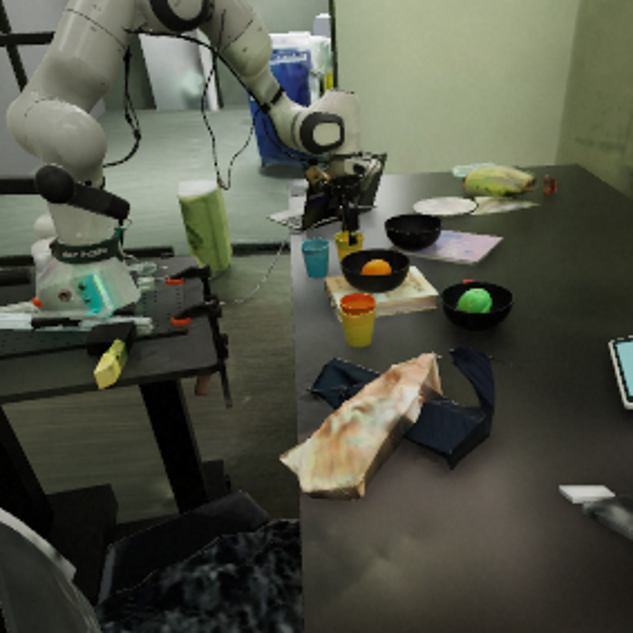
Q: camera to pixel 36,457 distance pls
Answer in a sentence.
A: The distance from the camera to pixel 36,457 is 2.32 metres.
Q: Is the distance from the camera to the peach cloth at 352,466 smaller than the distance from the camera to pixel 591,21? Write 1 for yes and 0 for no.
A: 1
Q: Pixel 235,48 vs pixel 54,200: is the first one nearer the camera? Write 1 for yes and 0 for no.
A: 0
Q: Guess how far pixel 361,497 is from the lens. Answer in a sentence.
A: The range from the camera to pixel 361,497 is 0.93 metres.
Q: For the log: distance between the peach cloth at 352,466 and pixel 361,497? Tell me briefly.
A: Straight-line distance, the peach cloth at 352,466 to pixel 361,497: 0.05 metres.
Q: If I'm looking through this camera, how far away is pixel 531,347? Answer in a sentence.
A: Pixel 531,347 sits 1.32 metres from the camera.
